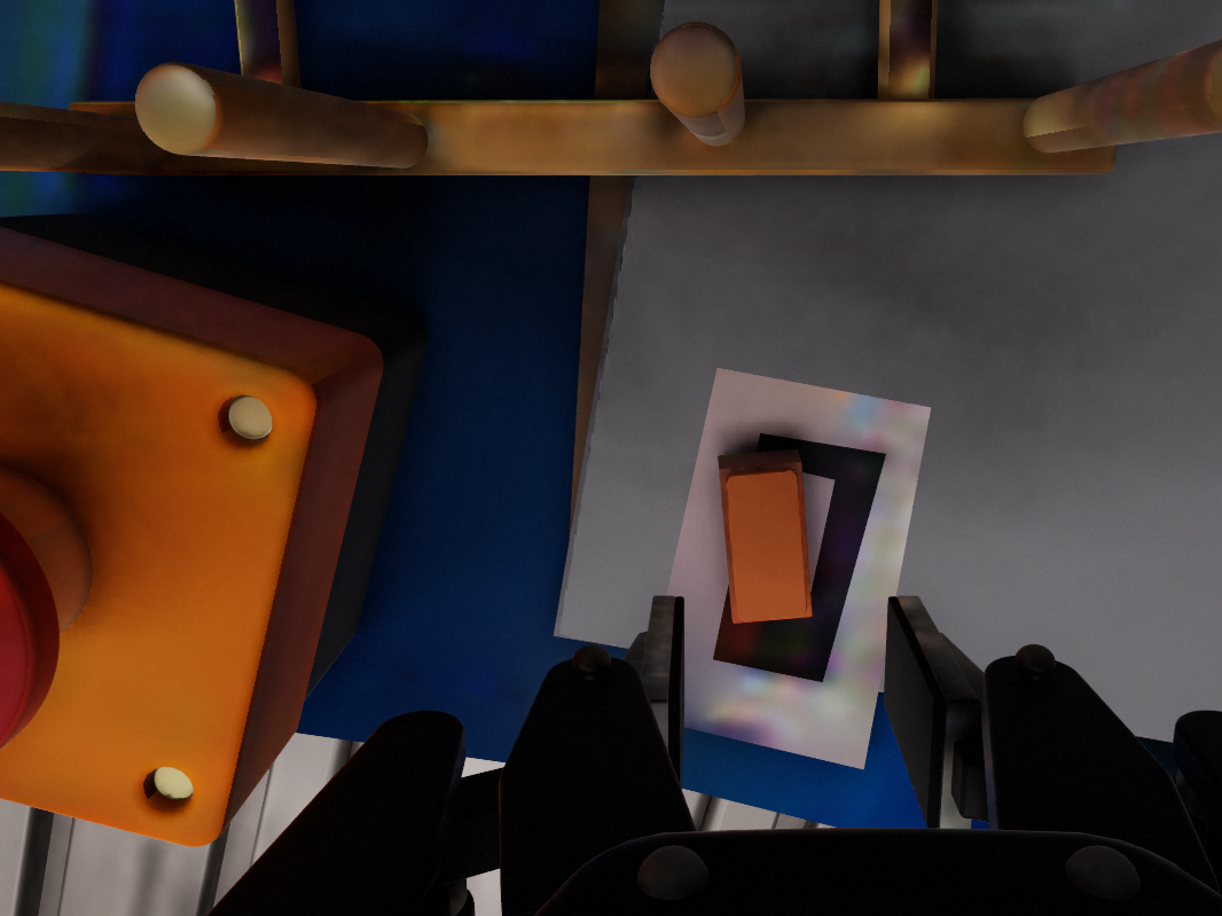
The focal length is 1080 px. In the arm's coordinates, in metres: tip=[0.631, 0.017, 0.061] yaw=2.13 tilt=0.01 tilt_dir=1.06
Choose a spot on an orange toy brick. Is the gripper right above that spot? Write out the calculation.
Orange toy brick: at (753, 485)
Going straight down, the gripper lands at: (773, 588)
Offset right in the image ≈ -0.004 m
Offset up in the image ≈ 0.020 m
Image right, in the arm's axes = (cos(yaw), sin(yaw)) = (cos(2.13), sin(2.13)) = (-0.531, 0.848)
Image up, in the arm's axes = (-sin(yaw), cos(yaw)) = (-0.848, -0.531)
Move = offset right * image right + offset up * image up = -0.004 * (-0.531, 0.848) + 0.020 * (-0.848, -0.531) = (-0.015, -0.014) m
Goal = tip + move = (0.631, 0.017) + (-0.015, -0.014) = (0.616, 0.003) m
Distance to move = sqrt((-0.015)^2 + (-0.014)^2) = 0.021 m
Lined up (within 0.02 m)? 0.021 >= 0.02, so no
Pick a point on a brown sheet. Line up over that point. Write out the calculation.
Brown sheet: at (598, 266)
Going straight down, the gripper lands at: (773, 588)
Offset right in the image ≈ -0.033 m
Offset up in the image ≈ 0.060 m
Image right, in the arm's axes = (cos(yaw), sin(yaw)) = (cos(2.13), sin(2.13)) = (-0.531, 0.848)
Image up, in the arm's axes = (-sin(yaw), cos(yaw)) = (-0.848, -0.531)
Move = offset right * image right + offset up * image up = -0.033 * (-0.531, 0.848) + 0.060 * (-0.848, -0.531) = (-0.033, -0.060) m
Goal = tip + move = (0.631, 0.017) + (-0.033, -0.060) = (0.598, -0.043) m
Distance to move = sqrt((-0.033)^2 + (-0.060)^2) = 0.068 m
Already lined up (within 0.02 m)? 0.068 >= 0.02, so no
